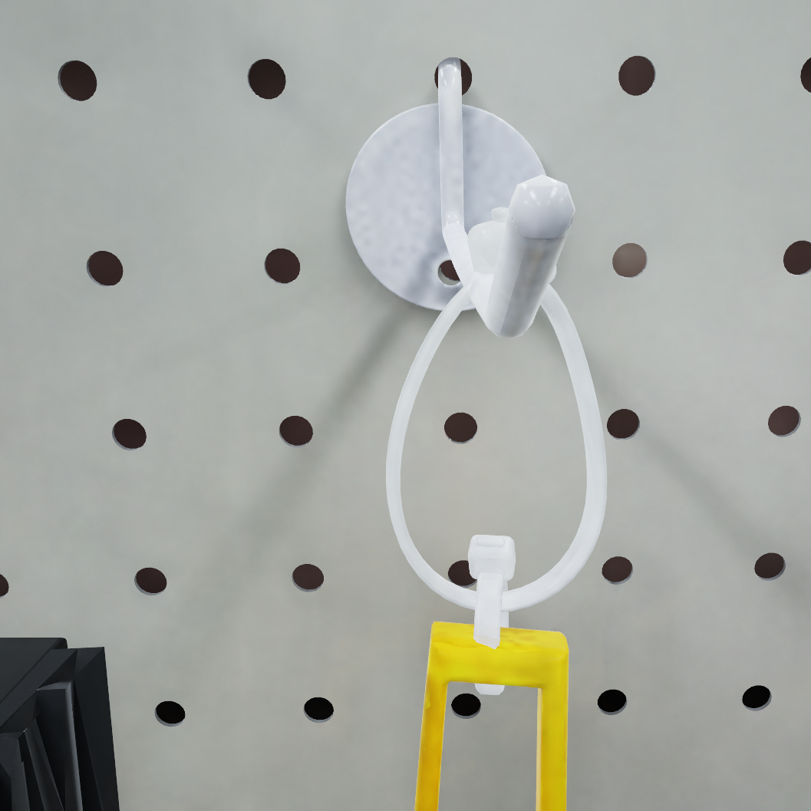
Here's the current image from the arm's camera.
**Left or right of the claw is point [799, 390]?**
right

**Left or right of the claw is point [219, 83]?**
left

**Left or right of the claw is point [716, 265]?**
right

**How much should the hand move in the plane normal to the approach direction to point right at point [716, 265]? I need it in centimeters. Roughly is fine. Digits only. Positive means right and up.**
3, 4

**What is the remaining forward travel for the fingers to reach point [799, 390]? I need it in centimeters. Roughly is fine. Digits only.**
9

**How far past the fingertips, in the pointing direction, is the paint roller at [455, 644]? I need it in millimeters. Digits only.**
8

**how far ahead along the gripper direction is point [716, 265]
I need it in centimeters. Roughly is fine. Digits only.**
9

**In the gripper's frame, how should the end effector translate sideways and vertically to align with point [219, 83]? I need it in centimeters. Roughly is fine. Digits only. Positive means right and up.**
-5, 7

